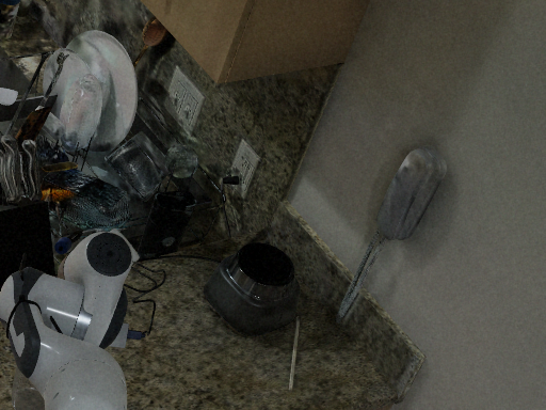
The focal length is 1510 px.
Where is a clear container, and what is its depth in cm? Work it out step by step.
Position in the image: (138, 168)
Opposite edges: (122, 144), (159, 184)
Apparent span = sqrt((159 - 122)^2 + (184 - 144)^2) = 54 px
True span ≈ 11.7 cm
Distance from the camera = focal length * true span / apparent span = 1510 * 11.7 / 54 = 327.2 cm
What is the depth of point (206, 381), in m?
2.879
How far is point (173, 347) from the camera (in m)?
2.921
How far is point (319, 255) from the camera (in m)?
3.140
